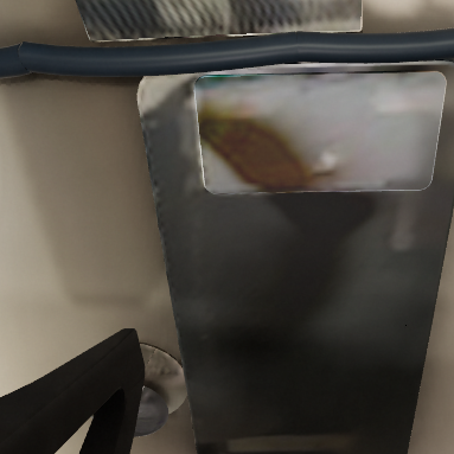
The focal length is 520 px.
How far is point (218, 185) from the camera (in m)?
0.125
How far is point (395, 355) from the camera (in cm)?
15.7
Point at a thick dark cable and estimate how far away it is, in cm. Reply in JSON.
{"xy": [115, 64], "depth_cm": 10.8}
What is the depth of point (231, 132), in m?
0.118
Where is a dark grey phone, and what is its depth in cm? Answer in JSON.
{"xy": [275, 288], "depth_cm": 14.3}
